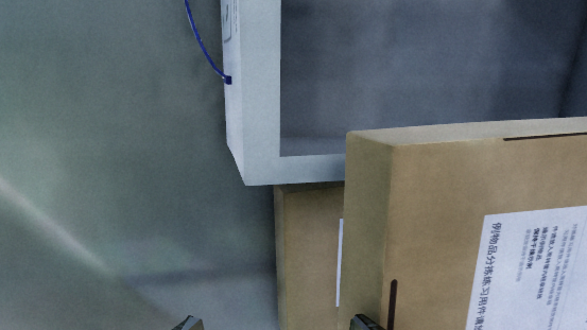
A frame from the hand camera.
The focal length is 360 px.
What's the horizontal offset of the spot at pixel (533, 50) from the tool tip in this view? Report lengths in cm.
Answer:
19.4 cm right
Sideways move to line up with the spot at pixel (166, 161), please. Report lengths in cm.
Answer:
7.0 cm left
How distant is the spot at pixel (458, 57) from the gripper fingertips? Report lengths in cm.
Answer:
about 22.6 cm
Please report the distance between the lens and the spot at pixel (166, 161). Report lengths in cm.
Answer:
about 23.7 cm
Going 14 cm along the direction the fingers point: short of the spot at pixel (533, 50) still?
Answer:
yes
